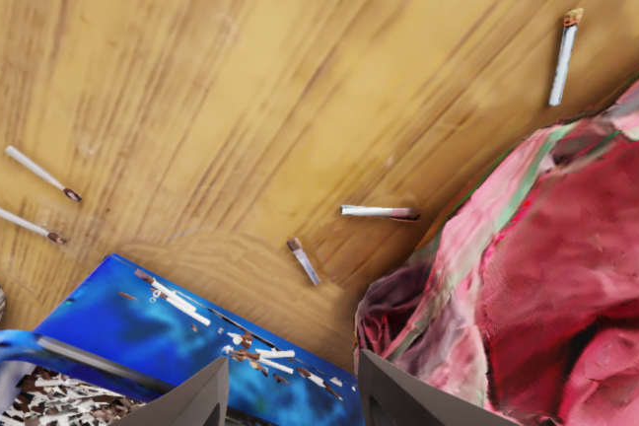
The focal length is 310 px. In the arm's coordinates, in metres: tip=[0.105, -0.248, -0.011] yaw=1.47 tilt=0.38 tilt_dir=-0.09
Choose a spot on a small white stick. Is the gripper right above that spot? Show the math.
Small white stick: at (22, 160)
Where the gripper would land: (290, 246)
Offset right in the picture ~ -0.122 m
Offset up in the picture ~ 0.050 m
Picture right, in the arm's axes = (cos(yaw), sin(yaw)) = (cos(1.47), sin(1.47)) = (0.101, 0.995)
Picture up, in the arm's axes = (-sin(yaw), cos(yaw)) = (-0.995, 0.101)
Move = offset right * picture right + offset up * picture up = -0.122 * (0.101, 0.995) + 0.050 * (-0.995, 0.101) = (-0.062, -0.116) m
Target = tip + move = (0.105, -0.248) + (-0.062, -0.116) = (0.043, -0.364) m
Length of the move = sqrt((-0.062)**2 + (-0.116)**2) = 0.132 m
Lined up (within 0.02 m)? 0.132 >= 0.02, so no
